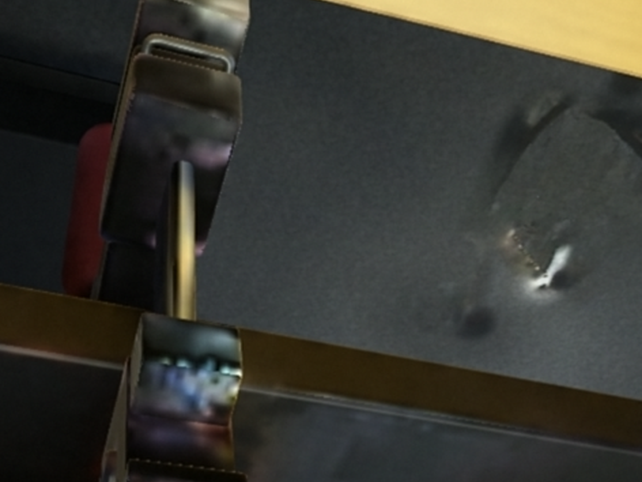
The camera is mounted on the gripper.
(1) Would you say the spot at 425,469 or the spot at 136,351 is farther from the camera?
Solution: spot at 425,469
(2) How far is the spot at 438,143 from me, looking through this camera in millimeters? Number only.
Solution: 1157
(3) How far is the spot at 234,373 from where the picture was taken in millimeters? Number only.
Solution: 144
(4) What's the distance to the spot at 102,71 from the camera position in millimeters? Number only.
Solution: 1063
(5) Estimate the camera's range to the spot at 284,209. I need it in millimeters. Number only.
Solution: 1188
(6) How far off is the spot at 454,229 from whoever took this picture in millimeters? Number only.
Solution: 1232
